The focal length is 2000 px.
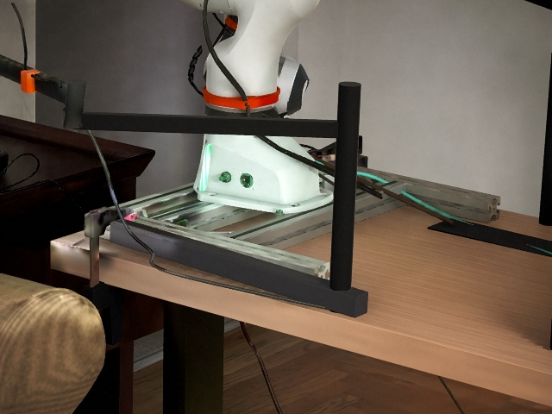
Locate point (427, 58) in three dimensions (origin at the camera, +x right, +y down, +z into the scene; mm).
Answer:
(342, -336, 4513)

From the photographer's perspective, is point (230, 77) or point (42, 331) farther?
point (230, 77)

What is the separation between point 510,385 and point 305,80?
1.11m

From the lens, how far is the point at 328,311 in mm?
2720

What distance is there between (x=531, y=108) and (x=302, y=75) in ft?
3.25

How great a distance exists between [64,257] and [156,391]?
1418 mm

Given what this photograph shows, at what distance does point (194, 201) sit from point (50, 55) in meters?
2.17

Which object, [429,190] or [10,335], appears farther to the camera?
[429,190]

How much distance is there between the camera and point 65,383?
2798 millimetres

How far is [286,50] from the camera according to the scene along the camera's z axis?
470.0 cm

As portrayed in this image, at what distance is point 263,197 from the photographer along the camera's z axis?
3.07 m

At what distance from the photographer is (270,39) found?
3044 mm

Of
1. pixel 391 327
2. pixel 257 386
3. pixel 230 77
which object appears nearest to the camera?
pixel 391 327

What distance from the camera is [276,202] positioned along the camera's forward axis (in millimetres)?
3063

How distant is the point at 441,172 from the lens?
4554 mm

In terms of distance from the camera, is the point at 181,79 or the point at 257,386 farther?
the point at 181,79

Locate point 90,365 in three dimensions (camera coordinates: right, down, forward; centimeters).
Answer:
(-26.1, 22.4, 282.5)

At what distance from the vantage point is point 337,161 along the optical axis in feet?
8.73

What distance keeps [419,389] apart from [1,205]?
1387 mm

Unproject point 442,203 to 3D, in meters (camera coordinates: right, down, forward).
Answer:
(0.267, -0.006, 3.212)

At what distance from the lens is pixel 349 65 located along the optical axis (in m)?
4.65

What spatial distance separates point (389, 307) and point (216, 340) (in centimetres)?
61.1

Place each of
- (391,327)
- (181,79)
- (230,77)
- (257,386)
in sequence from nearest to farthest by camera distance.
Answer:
1. (391,327)
2. (230,77)
3. (257,386)
4. (181,79)
